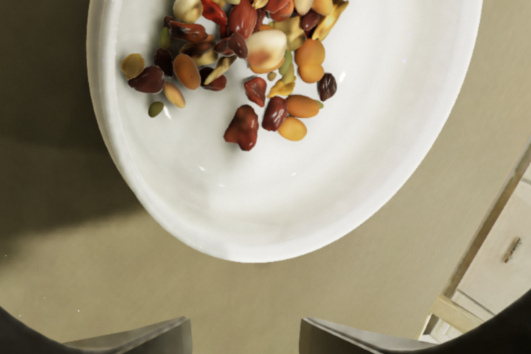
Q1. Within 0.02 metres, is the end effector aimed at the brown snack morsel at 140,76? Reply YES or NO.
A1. NO

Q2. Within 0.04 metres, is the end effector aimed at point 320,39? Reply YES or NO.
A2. NO

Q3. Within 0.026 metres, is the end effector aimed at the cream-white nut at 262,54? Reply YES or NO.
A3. NO

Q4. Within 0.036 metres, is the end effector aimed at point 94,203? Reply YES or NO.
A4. NO

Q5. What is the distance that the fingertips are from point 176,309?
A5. 0.169 metres

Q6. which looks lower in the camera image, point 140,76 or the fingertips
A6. the fingertips

